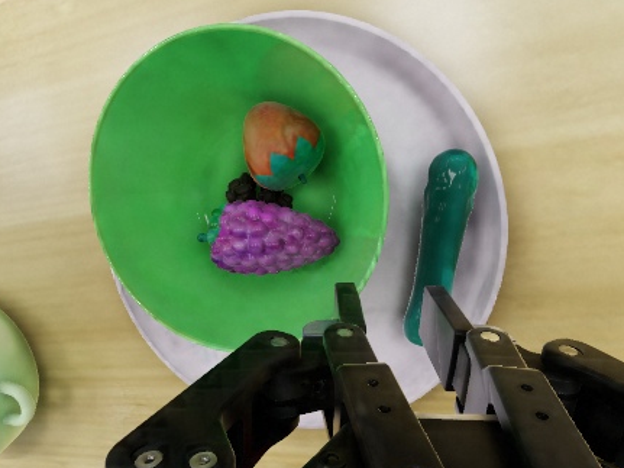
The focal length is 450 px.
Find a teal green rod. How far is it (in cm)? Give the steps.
Position in the image: (437, 254)
Endpoints: (420, 243), (460, 251)
Span in the image = sqrt((460 - 420)**2 + (251 - 243)**2) = 41 px
Real span ~ 2.1 cm
Depth = focal length * real span / span in the image = 450 * 2.1 / 41 = 23.0 cm
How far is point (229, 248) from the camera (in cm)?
24.9
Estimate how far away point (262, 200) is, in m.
0.27
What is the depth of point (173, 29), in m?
0.28
